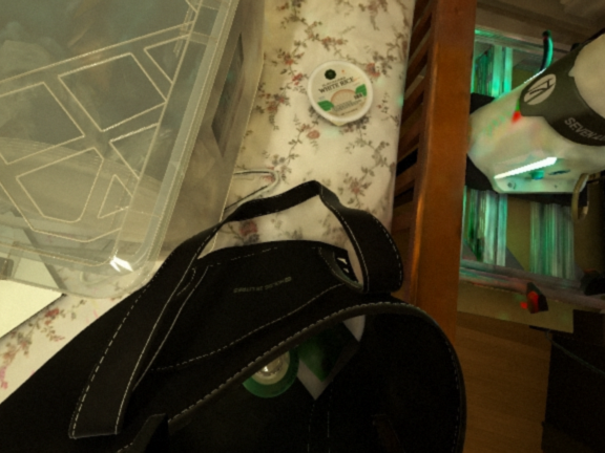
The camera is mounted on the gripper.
Am I right that the point at (x=241, y=34) is closer to the camera than the white rice bowl seen at (x=342, y=96), or not? Return a boolean.
Answer:
True
Am I right that the point at (x=376, y=178) is closer to the camera than the point at (x=280, y=277), or not? Return a boolean.
Answer:
False
Am I right that the point at (x=524, y=405) is closer to the camera than the point at (x=182, y=304), or not? Return a boolean.
Answer:
False
